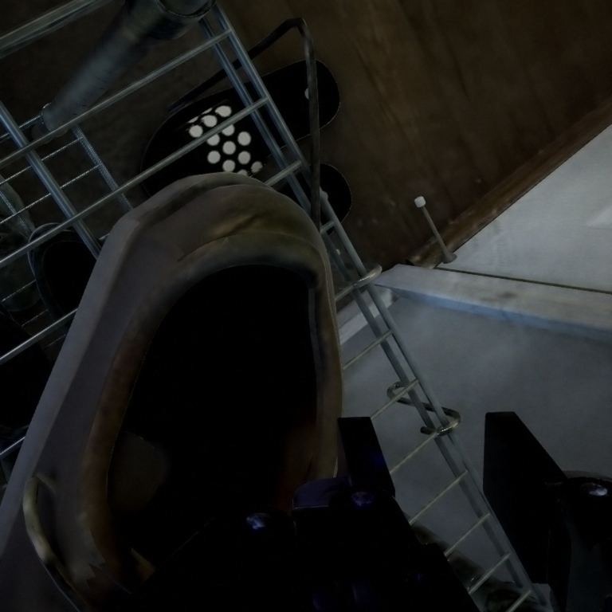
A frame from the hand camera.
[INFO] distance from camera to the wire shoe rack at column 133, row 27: 30.5cm
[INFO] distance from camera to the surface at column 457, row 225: 103.5cm
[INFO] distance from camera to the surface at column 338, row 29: 93.2cm
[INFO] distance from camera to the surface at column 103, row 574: 18.5cm
